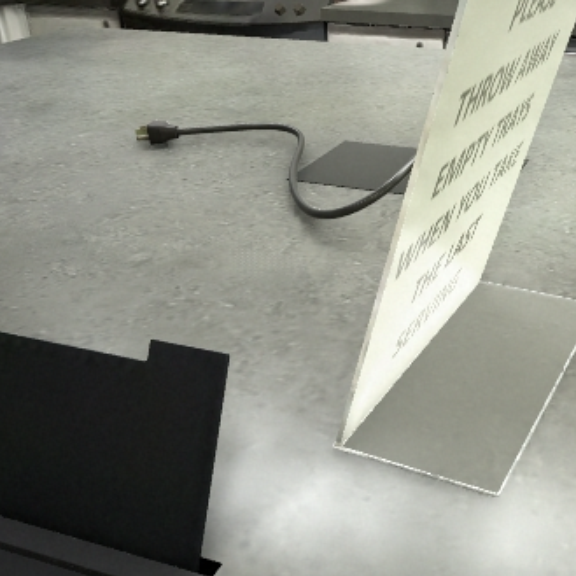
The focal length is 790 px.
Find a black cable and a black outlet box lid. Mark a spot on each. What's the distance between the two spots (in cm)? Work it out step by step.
Black cable: at (167, 132), depth ≈ 84.0 cm
Black outlet box lid: at (34, 457), depth ≈ 35.6 cm
Offset across the image ≈ 27.4 cm
Depth offset = 84.0 - 35.6 = 48.4 cm
Distance = √(offset across the image² + depth offset²) = √(27.4² + 48.4²) = 55.6 cm
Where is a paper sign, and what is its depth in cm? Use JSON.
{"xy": [461, 377], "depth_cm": 45.3}
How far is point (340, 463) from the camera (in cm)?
39.1
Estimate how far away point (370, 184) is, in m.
0.736
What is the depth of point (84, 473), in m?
0.348
